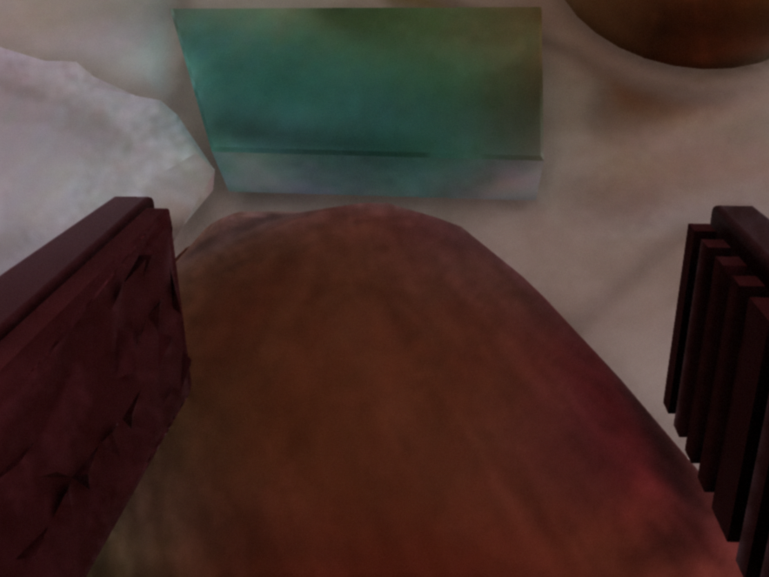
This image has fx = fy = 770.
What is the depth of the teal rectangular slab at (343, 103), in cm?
18.1
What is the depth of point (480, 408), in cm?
10.7
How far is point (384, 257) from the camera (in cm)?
12.7
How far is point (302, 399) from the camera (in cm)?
10.8
